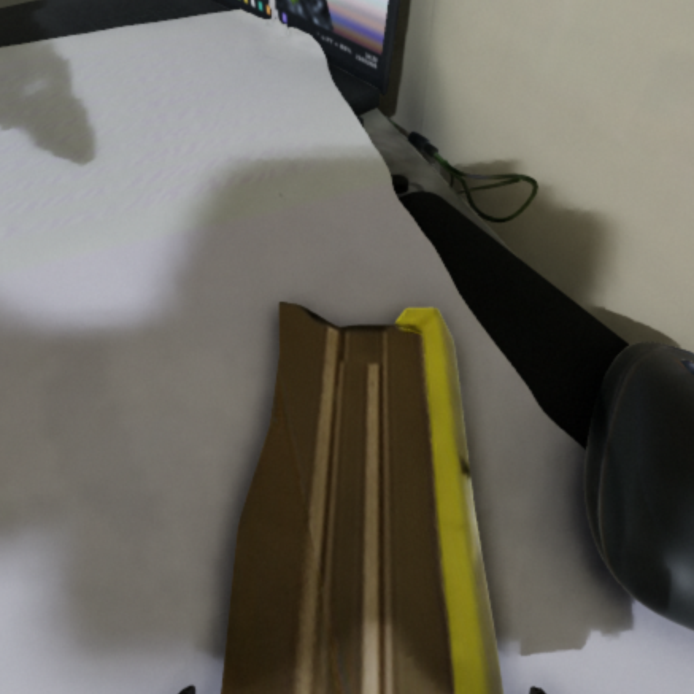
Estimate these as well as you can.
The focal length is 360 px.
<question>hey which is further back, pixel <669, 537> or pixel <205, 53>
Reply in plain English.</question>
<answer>Pixel <205, 53>, by depth.</answer>
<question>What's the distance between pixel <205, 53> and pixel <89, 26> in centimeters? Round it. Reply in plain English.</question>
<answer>Around 13 cm.</answer>
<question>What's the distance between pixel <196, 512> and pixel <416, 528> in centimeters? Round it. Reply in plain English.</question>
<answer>Estimated: 8 cm.</answer>
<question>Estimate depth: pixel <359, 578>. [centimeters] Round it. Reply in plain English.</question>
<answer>Approximately 10 cm.</answer>
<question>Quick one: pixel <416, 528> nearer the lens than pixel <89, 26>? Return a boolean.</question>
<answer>true</answer>
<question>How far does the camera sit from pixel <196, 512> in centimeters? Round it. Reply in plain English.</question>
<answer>It's 12 cm away.</answer>
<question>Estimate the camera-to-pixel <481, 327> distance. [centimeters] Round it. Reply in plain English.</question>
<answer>16 cm or so.</answer>
